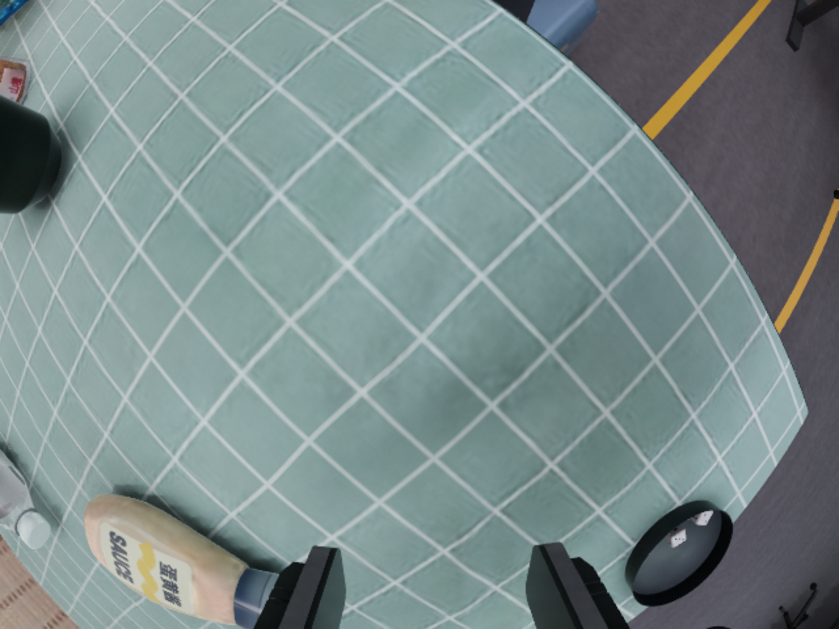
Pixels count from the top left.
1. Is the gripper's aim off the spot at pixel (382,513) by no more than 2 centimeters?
Nope
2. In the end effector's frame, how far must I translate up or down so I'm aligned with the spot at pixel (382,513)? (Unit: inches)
Down 1.7 inches
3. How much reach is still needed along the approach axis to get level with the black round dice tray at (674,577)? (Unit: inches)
3.5 inches
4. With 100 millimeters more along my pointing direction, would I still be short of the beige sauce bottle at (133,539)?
Nope
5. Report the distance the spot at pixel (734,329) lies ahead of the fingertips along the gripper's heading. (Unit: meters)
0.094 meters
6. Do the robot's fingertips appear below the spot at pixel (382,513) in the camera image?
Yep
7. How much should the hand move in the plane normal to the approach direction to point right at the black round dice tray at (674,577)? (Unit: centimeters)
Right 17.7 centimeters and down 12.6 centimeters
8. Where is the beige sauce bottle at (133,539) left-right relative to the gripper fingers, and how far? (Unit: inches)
Left 6.7 inches
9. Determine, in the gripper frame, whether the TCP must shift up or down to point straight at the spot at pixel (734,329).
Up
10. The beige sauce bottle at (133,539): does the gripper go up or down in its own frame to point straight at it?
Down
